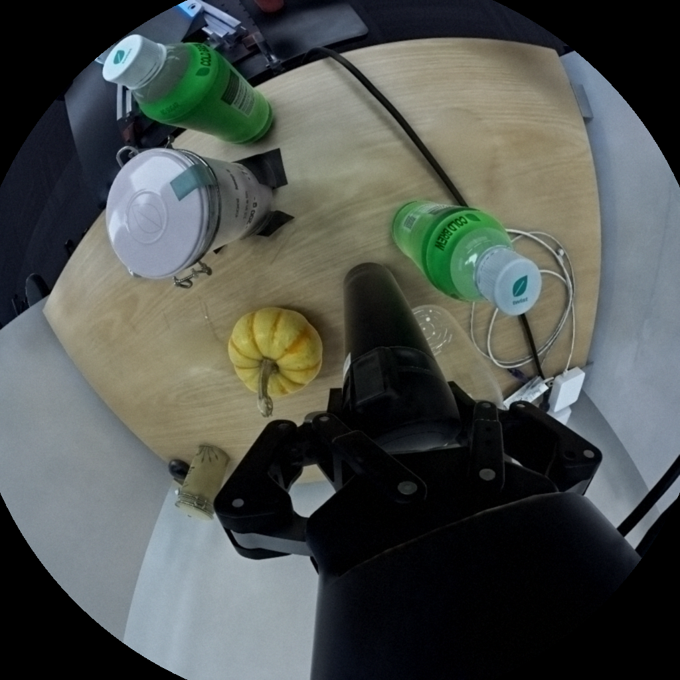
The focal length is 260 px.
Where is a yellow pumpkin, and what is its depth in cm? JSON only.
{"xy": [260, 351], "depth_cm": 29.5}
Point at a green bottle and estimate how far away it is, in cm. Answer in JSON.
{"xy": [464, 236], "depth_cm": 12.4}
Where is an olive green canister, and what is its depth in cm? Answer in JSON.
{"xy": [192, 503], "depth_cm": 39.5}
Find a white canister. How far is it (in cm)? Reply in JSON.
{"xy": [171, 230], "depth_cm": 12.5}
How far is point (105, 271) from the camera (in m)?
0.300
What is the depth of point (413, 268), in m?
0.304
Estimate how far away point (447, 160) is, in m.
0.230
